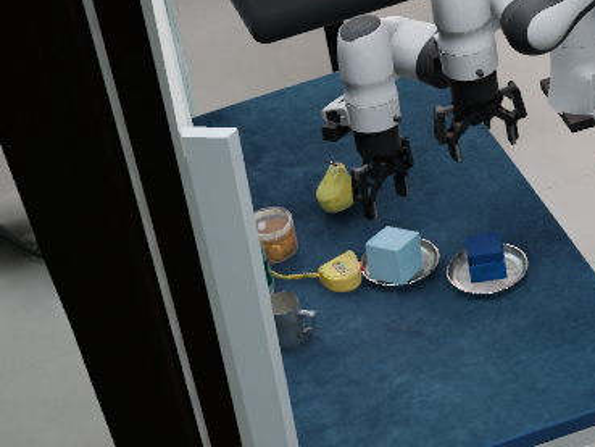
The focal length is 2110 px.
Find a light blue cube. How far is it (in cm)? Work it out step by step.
Location: (399, 252)
Edges: (367, 259), (422, 252)
Span in pixels = √((422 - 367)² + (259 - 252)²) = 55 px
True span ≈ 9.4 cm
Depth = focal length · true span / span in pixels = 2110 · 9.4 / 55 = 360.6 cm
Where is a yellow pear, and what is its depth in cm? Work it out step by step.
Location: (342, 199)
Edges: (334, 162), (334, 213)
Span in pixels = 213 - 162 = 51 px
True span ≈ 9.0 cm
Depth = focal length · true span / span in pixels = 2110 · 9.0 / 51 = 372.4 cm
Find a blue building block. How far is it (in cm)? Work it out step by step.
Location: (481, 263)
Edges: (482, 234), (489, 280)
Span in pixels = √((489 - 482)² + (280 - 234)²) = 47 px
True span ≈ 8.0 cm
Depth = focal length · true span / span in pixels = 2110 · 8.0 / 47 = 359.1 cm
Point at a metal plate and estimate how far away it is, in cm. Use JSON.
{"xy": [516, 260], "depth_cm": 359.8}
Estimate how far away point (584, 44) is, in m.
3.833
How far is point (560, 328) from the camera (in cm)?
343.9
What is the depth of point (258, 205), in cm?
385.0
